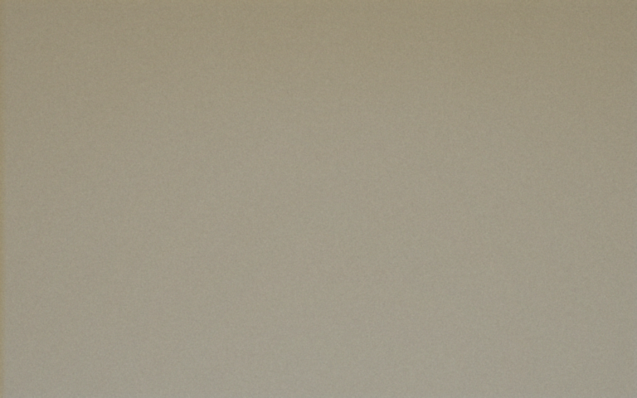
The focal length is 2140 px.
the point at (581,50) distance from lens (feet): 12
the point at (581,50) / the point at (624,212) distance (feet): 1
the point at (145,54) depth (feet): 12
the point at (315,111) depth (feet): 12
the point at (135,375) depth value (feet): 12
the point at (624,212) z-depth (feet): 12
lens-to-point at (230,125) distance (feet): 12
